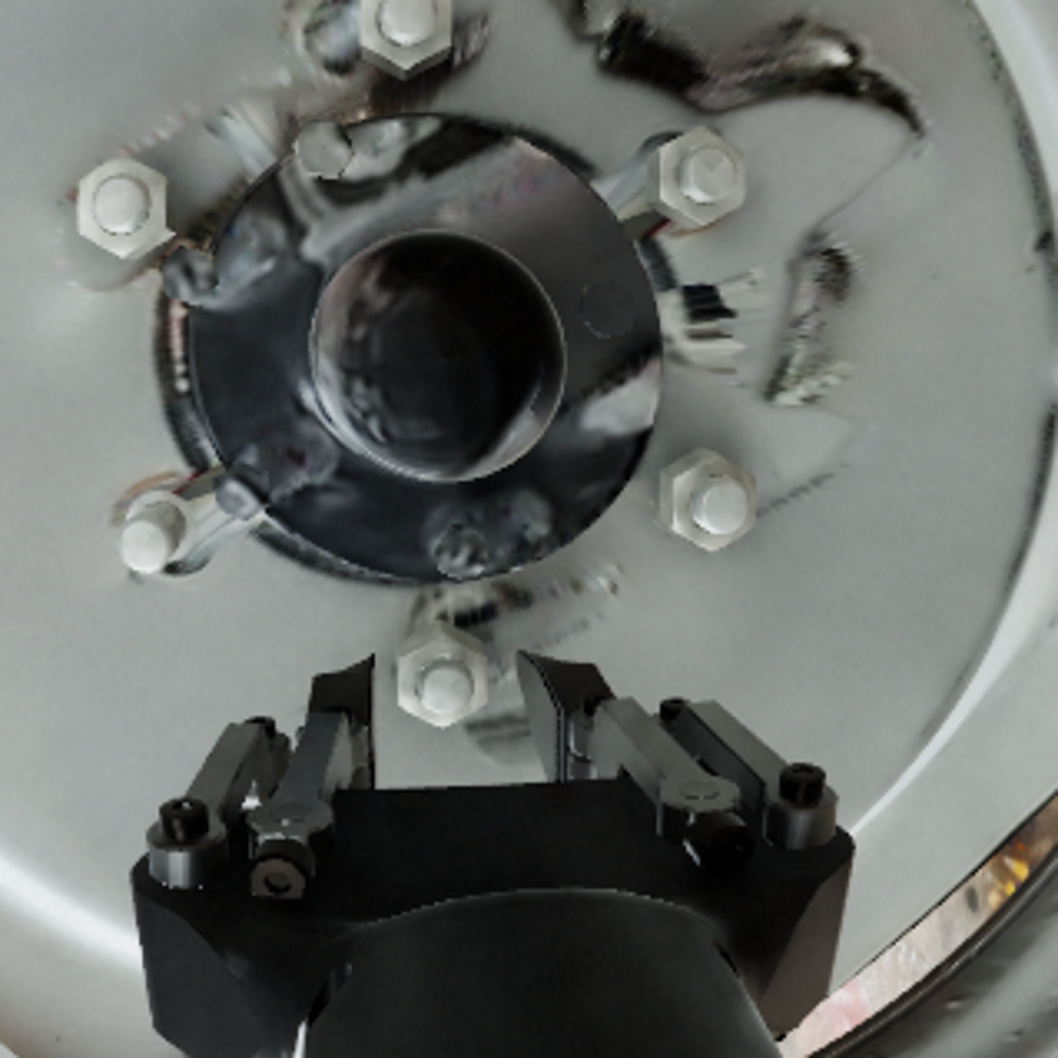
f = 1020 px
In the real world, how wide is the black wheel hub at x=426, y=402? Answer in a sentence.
Side to side, the width of the black wheel hub at x=426, y=402 is about 9.6cm.

